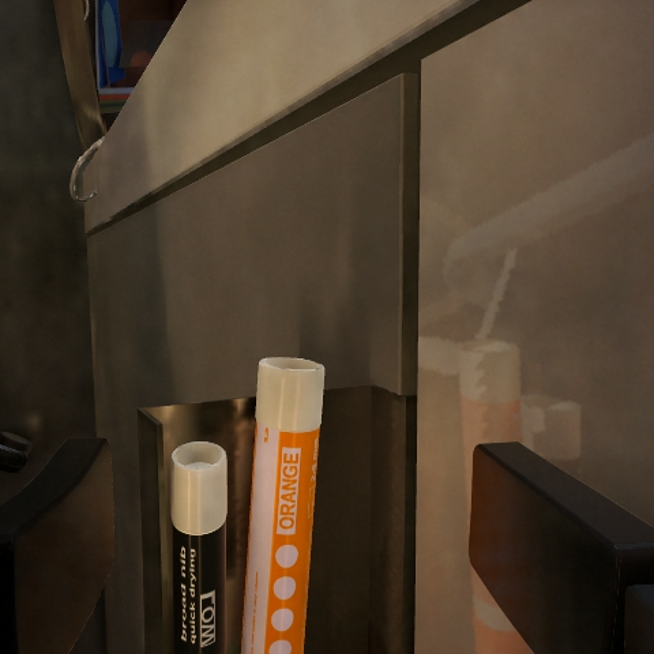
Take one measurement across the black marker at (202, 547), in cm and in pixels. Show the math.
True span ≈ 1.3 cm
Endpoints: (173, 547), (225, 547)
Span in pixels = 225 − 173 = 52 px
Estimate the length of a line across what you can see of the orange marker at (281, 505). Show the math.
True span ≈ 1.7 cm
Endpoints: (250, 504), (313, 508)
Span in pixels = √((313 − 250)² + (508 − 504)²) = 63 px
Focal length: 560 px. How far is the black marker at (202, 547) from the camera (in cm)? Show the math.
Distance = focal length × true span ÷ span in pixels = 560 × 1.3 ÷ 52 = 14.0 cm
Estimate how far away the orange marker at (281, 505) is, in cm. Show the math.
Distance = focal length × true span ÷ span in pixels = 560 × 1.7 ÷ 63 = 15.1 cm
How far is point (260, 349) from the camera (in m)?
0.267
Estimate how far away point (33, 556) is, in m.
0.062
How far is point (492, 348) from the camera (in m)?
0.133
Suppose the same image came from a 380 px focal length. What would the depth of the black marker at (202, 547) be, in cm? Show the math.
Distance = focal length × true span ÷ span in pixels = 380 × 1.3 ÷ 52 = 9.5 cm
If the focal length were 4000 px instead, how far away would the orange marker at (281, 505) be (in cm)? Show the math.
Distance = focal length × true span ÷ span in pixels = 4000 × 1.7 ÷ 63 = 107.9 cm
